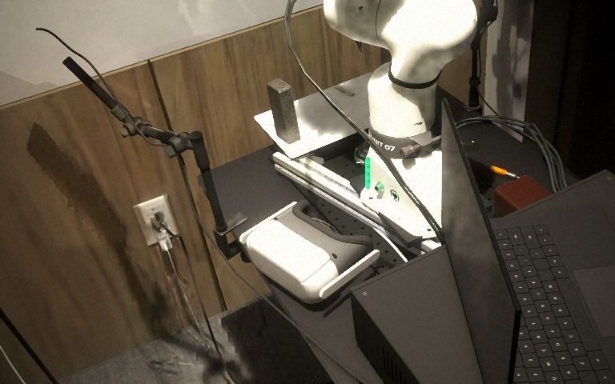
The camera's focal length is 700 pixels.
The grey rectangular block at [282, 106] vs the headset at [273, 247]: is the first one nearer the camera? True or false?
False.
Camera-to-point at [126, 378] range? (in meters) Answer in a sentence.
The camera is 2.02 metres from the point at [126, 378].
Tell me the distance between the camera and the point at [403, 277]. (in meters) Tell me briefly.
About 1.00 metres.
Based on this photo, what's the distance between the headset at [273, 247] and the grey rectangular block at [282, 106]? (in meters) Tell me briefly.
approx 0.34 metres
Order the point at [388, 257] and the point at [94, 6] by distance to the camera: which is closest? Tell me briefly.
Looks like the point at [388, 257].
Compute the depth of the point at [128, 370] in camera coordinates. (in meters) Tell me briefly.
Close to 2.04 metres.
